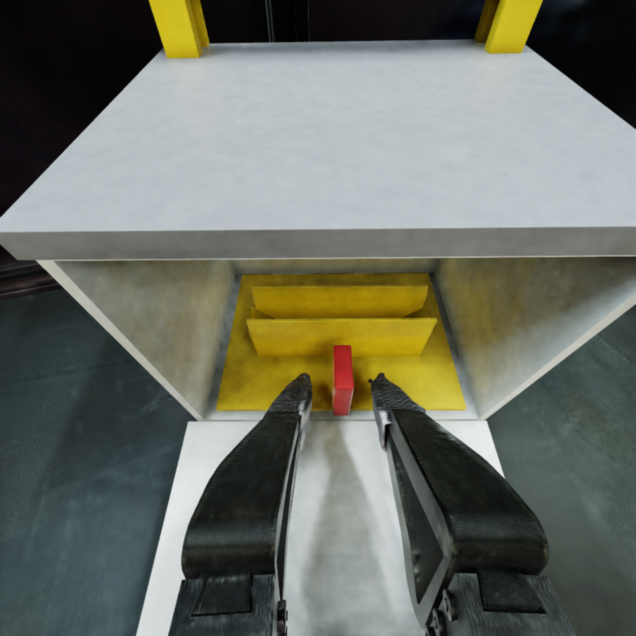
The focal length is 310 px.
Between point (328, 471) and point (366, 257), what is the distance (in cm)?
11.1

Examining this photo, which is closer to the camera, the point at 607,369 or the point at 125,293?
the point at 125,293

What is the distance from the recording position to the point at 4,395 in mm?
206

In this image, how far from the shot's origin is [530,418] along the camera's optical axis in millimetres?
193

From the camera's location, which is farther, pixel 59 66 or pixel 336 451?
pixel 59 66

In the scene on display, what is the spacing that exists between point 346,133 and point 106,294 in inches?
3.11

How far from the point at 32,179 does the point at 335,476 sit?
0.274m

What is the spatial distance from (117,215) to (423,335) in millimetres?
132

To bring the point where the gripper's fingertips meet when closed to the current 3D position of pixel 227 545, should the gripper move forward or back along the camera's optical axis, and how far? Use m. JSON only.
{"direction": "back", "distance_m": 0.081}

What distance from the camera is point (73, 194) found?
0.228ft

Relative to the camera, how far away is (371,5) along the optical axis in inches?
7.58

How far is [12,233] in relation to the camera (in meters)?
0.063

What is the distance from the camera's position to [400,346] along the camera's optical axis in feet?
0.534

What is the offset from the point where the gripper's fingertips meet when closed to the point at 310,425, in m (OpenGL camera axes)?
(-0.013, -0.024, -0.007)

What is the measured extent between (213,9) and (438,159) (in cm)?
18.8

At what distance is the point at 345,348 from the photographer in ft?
0.451

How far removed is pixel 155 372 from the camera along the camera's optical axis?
11.3cm

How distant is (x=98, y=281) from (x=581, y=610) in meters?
0.235

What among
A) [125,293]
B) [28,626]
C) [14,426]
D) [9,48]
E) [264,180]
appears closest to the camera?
[264,180]

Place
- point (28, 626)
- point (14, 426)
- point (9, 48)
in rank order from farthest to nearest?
point (14, 426), point (9, 48), point (28, 626)

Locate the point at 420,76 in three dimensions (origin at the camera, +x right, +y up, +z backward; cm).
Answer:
(3.6, 8.5, -11.0)

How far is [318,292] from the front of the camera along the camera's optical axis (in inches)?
6.20

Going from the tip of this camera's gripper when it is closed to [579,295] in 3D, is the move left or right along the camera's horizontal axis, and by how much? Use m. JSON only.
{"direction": "right", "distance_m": 0.068}

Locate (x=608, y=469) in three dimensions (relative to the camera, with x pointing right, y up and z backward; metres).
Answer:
(0.163, -0.085, -0.176)

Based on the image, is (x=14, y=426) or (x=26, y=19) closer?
(x=26, y=19)

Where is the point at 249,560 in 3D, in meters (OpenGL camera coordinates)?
(-0.014, -0.051, -0.066)

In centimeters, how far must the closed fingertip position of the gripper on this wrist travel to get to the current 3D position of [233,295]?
9.6
